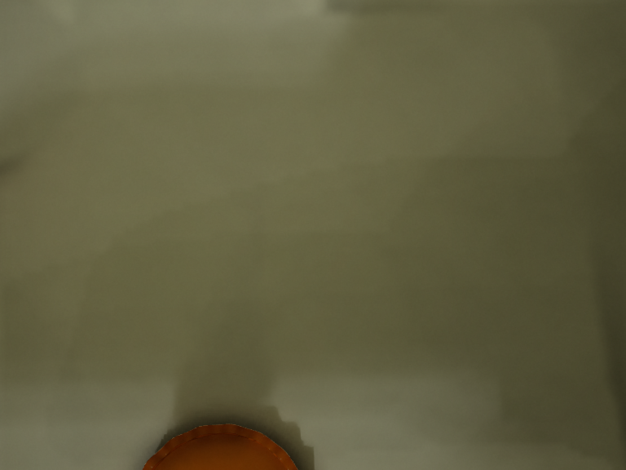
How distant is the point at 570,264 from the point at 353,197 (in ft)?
0.157

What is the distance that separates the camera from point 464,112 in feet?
0.552

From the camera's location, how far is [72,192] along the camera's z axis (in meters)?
0.156

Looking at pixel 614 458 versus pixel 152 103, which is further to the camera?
pixel 152 103

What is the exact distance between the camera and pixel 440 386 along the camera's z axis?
0.147m

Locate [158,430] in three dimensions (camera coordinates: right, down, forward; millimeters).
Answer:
(-29, 37, 141)

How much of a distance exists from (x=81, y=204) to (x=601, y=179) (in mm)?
112

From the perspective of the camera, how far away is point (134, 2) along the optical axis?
0.174 meters

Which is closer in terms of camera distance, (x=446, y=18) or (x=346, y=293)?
(x=346, y=293)

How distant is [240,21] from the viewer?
174 mm

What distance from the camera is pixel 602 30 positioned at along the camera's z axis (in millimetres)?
178

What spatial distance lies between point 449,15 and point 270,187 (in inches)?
2.40

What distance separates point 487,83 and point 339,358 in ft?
0.236

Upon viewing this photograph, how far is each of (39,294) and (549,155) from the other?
11.2cm

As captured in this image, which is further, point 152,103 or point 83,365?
point 152,103

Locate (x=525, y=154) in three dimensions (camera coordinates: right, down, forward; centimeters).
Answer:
(4.7, -1.8, 16.6)

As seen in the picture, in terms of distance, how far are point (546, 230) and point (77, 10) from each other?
0.116 metres

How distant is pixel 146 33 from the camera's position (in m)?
0.171

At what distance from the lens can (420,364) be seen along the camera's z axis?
148 mm

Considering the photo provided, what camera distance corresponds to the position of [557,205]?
0.531 feet

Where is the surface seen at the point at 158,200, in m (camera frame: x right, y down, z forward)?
(-0.032, -0.007, 0.157)
